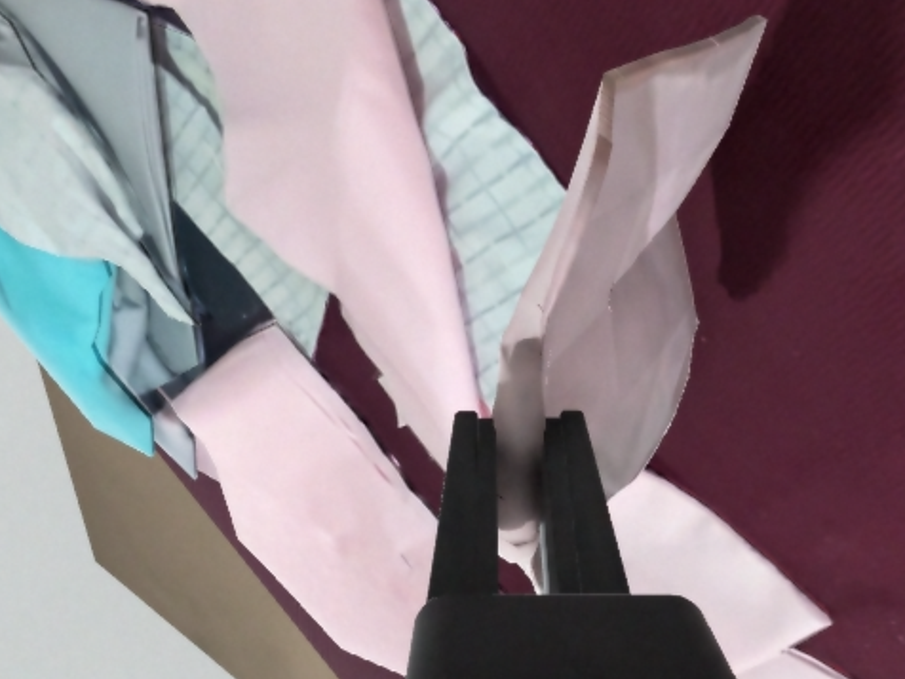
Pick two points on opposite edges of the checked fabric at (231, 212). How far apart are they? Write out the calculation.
Actual size ~ 15.9 cm
Edge pixels: (157, 68), (306, 355)
Apparent size = sqrt((306 - 157)**2 + (355 - 68)**2) = 323 px
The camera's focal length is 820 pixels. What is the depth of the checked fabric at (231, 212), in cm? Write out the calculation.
Depth = focal length * actual size / apparent size = 820 * 15.9 / 323 = 40.4 cm
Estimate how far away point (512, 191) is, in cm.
31.2
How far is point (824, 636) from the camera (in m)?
0.34
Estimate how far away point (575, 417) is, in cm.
14.2
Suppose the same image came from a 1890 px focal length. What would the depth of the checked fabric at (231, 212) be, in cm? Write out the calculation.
Depth = focal length * actual size / apparent size = 1890 * 15.9 / 323 = 93.0 cm
